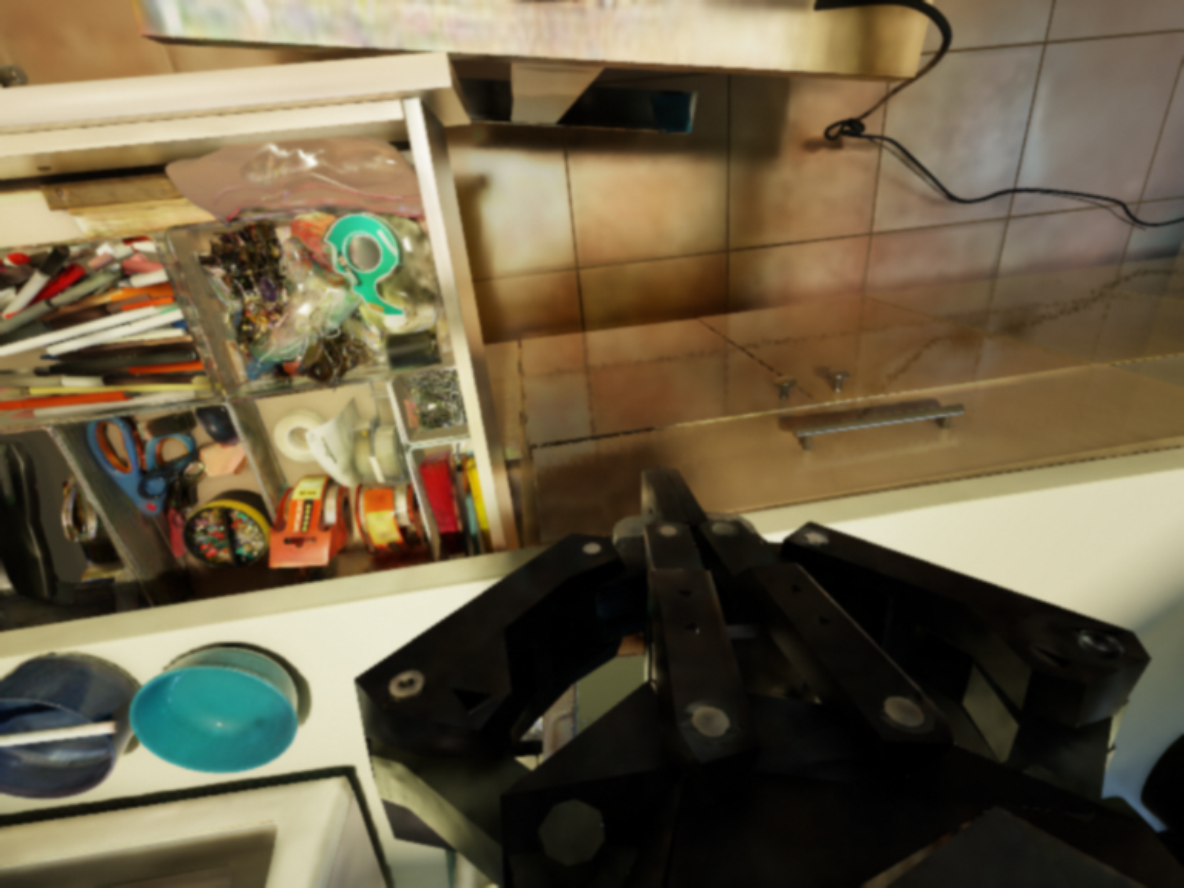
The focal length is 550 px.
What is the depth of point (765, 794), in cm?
6.7
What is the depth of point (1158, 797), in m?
0.716
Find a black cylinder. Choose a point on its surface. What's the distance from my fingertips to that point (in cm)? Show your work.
Where the fingertips would meet: pixel (657, 496), depth ≈ 17.1 cm
Black cylinder: pixel (426, 341), depth ≈ 52.3 cm
Forward = object depth - fingertip depth = 52.3 - 17.1 = 35.2 cm
Right of the fingertips ≈ -17.9 cm
Down from the fingertips ≈ -11.4 cm
Straight-line distance = √(forward² + right² + down²) = √(35.2² + (-17.9)² + (-11.4)²) = 41.1 cm
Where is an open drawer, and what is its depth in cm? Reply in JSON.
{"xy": [156, 130], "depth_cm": 35.7}
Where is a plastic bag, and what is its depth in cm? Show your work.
Location: (218, 181)
Edges: (292, 139), (296, 209)
Size in the image = √((296 - 292)² + (209 - 139)²) = 70 px
Actual size ≈ 5.2 cm
Distance from the camera = focal length · actual size / size in the image = 550 · 5.2 / 70 = 40.9 cm
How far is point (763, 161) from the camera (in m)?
1.219
